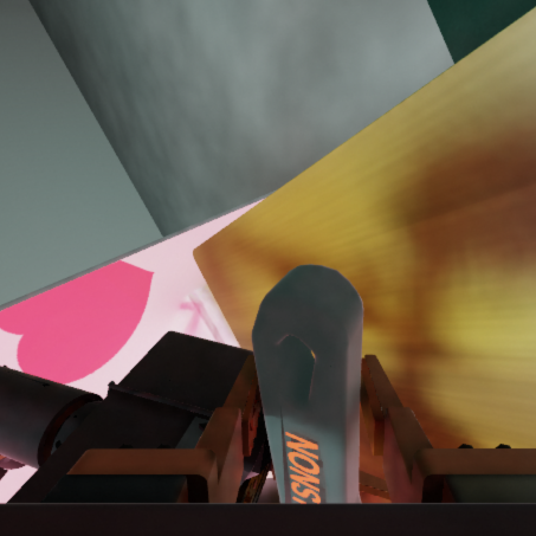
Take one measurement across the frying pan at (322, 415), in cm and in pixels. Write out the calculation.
Real size ≈ 3.2 cm
Edges: (259, 383), (360, 383)
Size in pixels = 360 - 259 = 101 px
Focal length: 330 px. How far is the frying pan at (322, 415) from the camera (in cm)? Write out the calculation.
Distance = focal length * real size / size in pixels = 330 * 3.2 / 101 = 10.5 cm
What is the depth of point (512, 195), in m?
0.158
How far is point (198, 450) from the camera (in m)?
0.067
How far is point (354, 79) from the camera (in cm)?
99.2
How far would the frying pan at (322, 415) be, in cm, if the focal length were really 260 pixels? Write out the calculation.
Distance = focal length * real size / size in pixels = 260 * 3.2 / 101 = 8.2 cm
